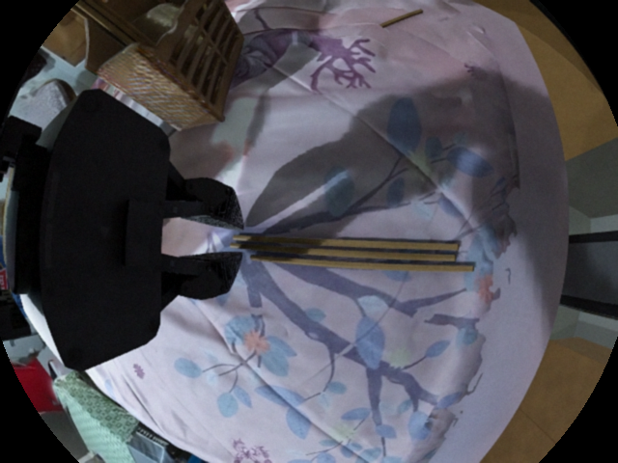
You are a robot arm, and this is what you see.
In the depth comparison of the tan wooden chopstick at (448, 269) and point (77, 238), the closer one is point (77, 238).
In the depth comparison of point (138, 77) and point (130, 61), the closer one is point (130, 61).
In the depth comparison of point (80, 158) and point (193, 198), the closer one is point (80, 158).
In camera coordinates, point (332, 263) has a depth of 18.6 centimetres.
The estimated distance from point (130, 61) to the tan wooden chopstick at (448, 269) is 31.7 centimetres.
